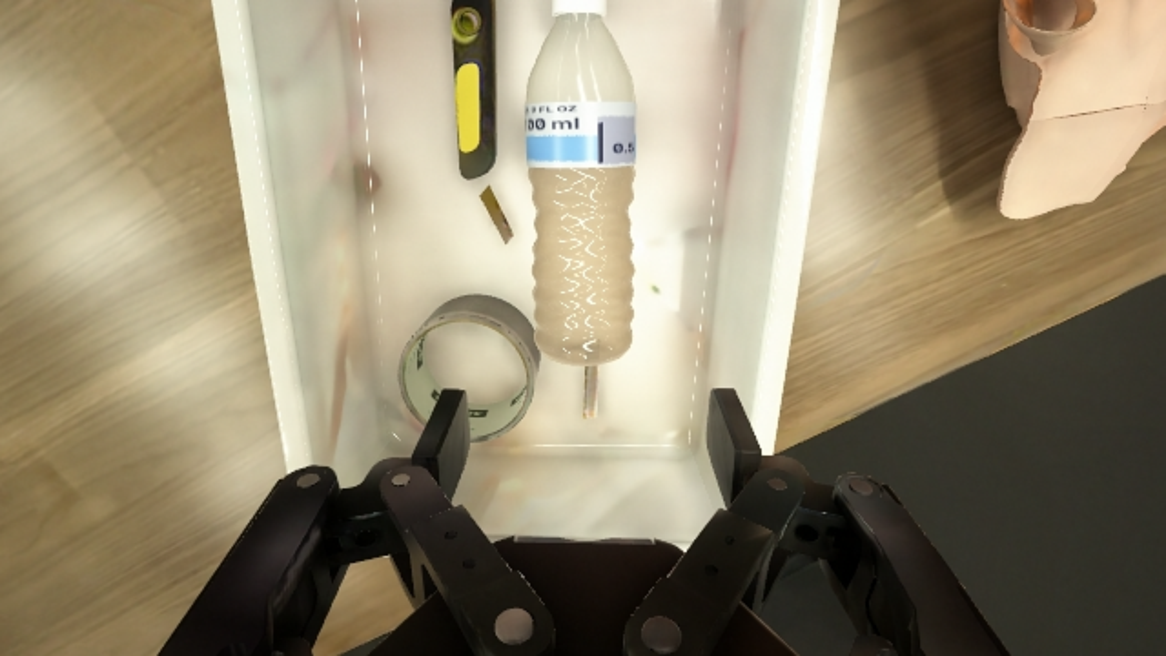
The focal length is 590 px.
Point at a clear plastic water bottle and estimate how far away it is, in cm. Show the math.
Pixel: (578, 110)
Edges: (581, 13), (581, 366)
Size in pixels = 366 - 13 = 353 px
Physical size ≈ 18.5 cm
Distance from the camera = focal length * physical size / size in pixels = 590 * 18.5 / 353 = 30.9 cm
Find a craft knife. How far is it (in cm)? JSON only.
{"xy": [476, 141], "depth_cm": 34.1}
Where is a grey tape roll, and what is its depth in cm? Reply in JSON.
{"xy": [511, 414], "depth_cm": 37.5}
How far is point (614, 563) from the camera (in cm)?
11.6
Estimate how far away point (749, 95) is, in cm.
31.6
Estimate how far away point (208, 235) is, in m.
0.380
